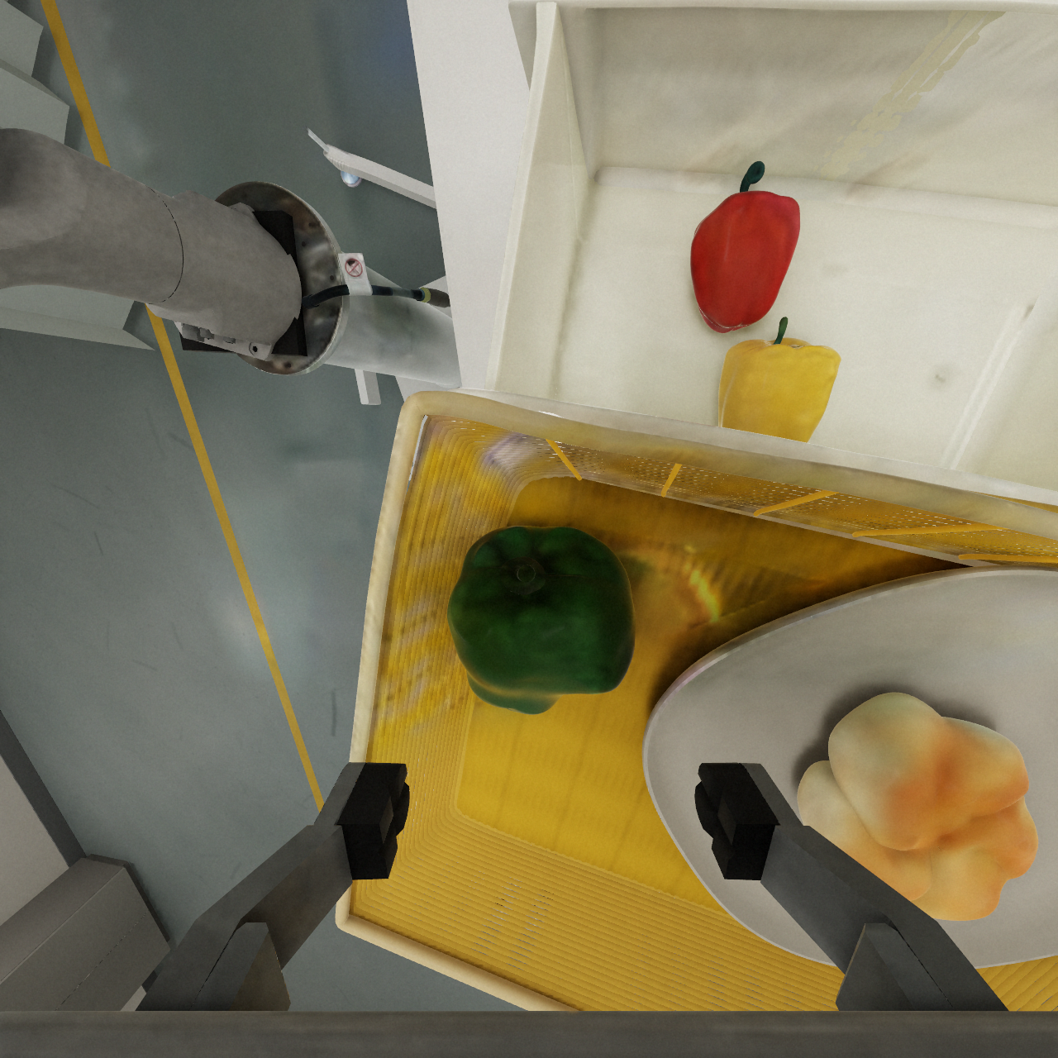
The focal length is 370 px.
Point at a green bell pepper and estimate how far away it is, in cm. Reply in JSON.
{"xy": [509, 629], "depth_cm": 13.4}
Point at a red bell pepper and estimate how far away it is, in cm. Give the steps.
Location: (742, 277)
Edge pixels: (705, 217), (781, 285)
Span in the image = sqrt((781 - 705)**2 + (285 - 217)**2) = 102 px
True span ~ 6.8 cm
Depth = focal length * true span / span in the image = 370 * 6.8 / 102 = 24.7 cm
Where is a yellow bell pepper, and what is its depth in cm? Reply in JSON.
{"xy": [752, 370], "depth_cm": 25.6}
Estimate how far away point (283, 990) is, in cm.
6.7
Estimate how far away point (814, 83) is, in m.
0.201
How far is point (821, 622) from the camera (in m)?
0.171
